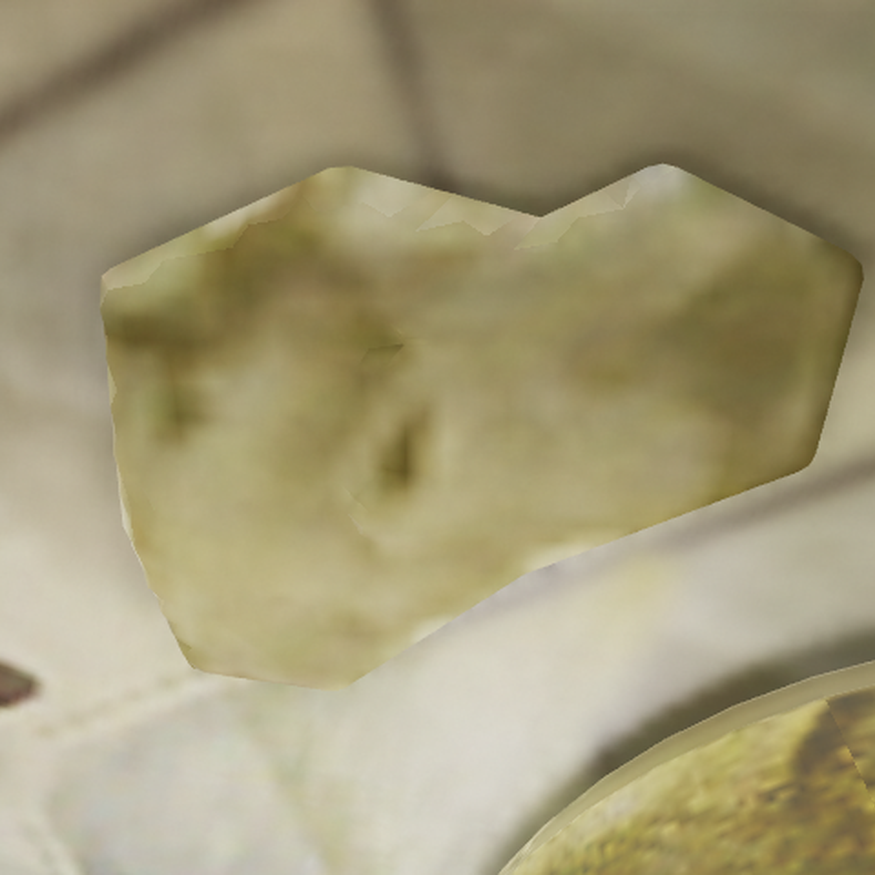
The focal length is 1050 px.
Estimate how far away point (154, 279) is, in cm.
9.2
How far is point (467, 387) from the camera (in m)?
0.095
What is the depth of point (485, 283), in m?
0.089
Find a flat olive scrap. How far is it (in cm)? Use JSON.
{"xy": [281, 385], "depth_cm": 9.4}
